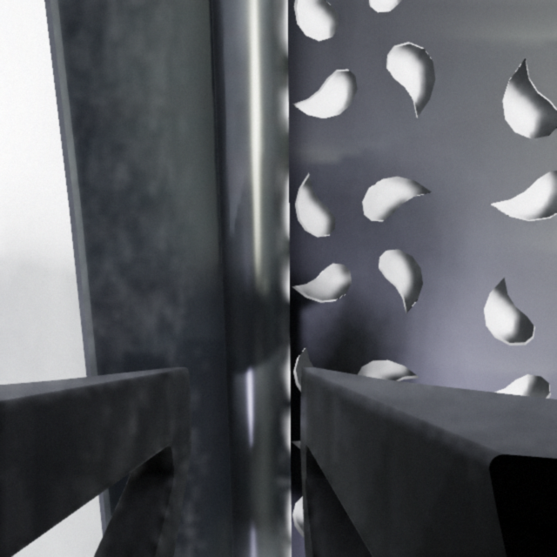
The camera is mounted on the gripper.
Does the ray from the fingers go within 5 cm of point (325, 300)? yes
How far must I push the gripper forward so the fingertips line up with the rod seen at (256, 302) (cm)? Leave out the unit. 1.0
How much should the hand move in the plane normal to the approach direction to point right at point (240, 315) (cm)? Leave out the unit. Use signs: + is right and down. (-0.1, -1.2)
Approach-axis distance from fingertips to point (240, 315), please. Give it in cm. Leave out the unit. 1.0
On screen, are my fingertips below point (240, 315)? yes
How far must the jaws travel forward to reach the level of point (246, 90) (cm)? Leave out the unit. 1.0
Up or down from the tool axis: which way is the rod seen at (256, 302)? up
